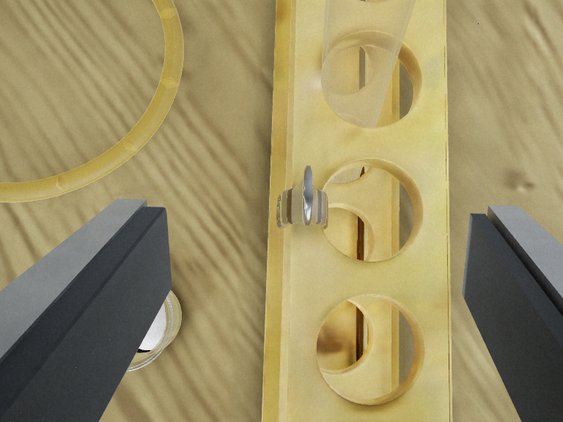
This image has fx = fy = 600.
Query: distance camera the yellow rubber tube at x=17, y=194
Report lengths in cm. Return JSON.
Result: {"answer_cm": 27.8}
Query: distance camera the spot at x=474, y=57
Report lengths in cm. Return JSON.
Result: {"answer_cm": 30.7}
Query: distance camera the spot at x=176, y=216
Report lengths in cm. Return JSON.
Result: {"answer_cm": 28.8}
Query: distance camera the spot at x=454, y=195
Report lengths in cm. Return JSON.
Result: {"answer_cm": 29.6}
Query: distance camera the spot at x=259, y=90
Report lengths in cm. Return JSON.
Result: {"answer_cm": 29.9}
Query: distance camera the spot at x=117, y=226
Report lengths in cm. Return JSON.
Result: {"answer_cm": 7.4}
